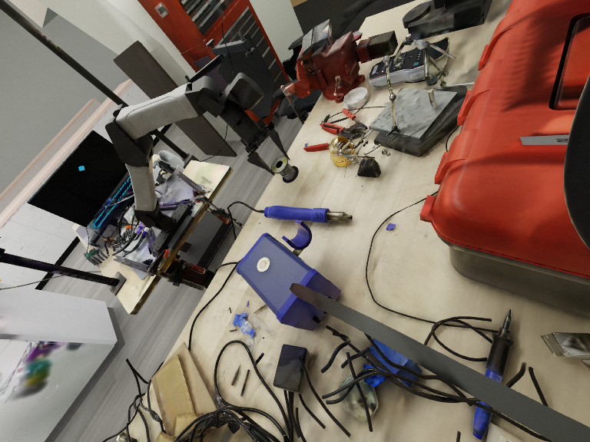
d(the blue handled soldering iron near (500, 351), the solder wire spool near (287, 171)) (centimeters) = 53.0
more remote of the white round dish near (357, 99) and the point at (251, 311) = white round dish near (357, 99)
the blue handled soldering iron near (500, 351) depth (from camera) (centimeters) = 30.2
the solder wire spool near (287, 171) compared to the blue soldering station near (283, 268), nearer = blue soldering station
